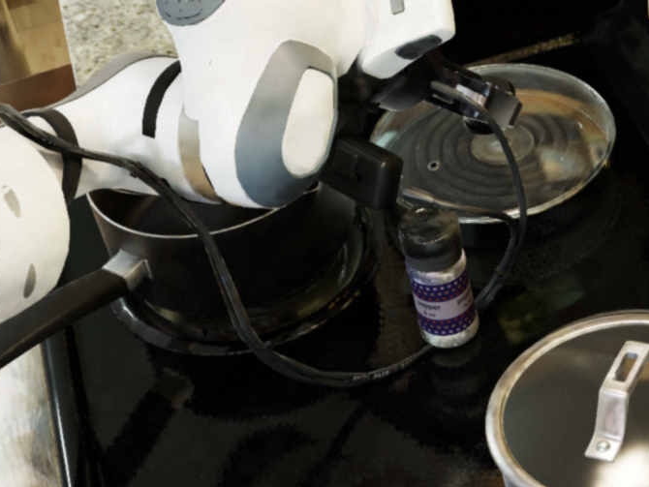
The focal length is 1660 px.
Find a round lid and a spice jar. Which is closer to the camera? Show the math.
Round lid: at (612, 421), depth: about 97.6 cm
Spice jar: at (447, 314), depth: about 122.6 cm
Depths: 97.6 < 122.6
Answer: round lid
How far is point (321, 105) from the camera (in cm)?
109.6
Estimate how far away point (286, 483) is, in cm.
118.2
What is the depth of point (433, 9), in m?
1.141
